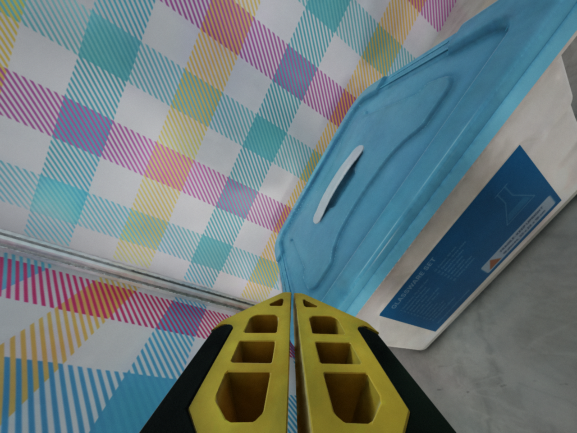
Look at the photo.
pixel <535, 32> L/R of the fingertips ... right
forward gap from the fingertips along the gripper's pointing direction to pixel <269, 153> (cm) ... 42.4
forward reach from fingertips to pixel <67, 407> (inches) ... 2.0
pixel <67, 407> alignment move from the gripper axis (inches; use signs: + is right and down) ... -11.9, 10.0
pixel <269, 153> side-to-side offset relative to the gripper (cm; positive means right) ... -5.7
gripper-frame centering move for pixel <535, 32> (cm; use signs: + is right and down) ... 12.9, -13.1
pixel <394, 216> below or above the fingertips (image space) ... above
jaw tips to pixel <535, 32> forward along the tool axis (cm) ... 5.7
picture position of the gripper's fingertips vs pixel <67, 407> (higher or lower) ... higher
